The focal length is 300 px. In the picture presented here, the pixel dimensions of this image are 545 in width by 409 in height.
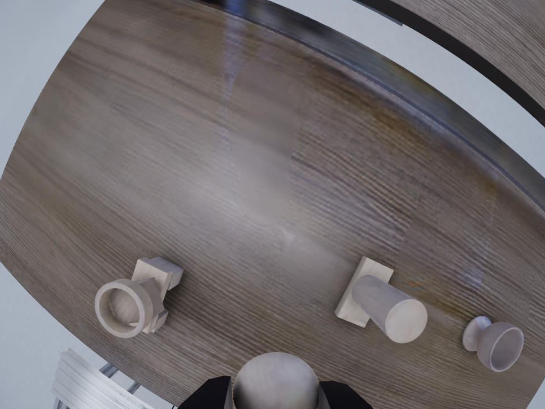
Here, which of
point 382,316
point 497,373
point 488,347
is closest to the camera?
point 382,316

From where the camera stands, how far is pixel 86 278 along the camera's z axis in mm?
275

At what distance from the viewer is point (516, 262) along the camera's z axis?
0.871 feet

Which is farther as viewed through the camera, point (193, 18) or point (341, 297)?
point (193, 18)

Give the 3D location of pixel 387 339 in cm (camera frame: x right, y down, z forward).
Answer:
(11.5, 13.5, 26.5)

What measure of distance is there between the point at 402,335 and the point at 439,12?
0.209 metres

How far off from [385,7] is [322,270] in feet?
0.731

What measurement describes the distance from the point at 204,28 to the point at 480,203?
14.09 inches

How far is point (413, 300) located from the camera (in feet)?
0.540

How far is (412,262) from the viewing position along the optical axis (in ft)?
0.883

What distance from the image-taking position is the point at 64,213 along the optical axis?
28.0 centimetres

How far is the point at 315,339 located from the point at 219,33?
13.04 inches

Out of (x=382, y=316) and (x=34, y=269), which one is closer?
(x=382, y=316)

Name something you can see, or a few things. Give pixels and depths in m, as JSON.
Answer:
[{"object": "wooden egg cup", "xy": [500, 347], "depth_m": 0.228}, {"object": "ring", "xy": [143, 307], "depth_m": 0.182}, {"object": "cylinder", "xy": [389, 302], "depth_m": 0.173}]

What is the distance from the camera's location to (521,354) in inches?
10.15

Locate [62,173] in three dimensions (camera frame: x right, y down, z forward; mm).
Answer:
(-238, -35, 282)

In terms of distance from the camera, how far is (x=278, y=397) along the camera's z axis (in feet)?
0.357

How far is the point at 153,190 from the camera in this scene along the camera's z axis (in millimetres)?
279
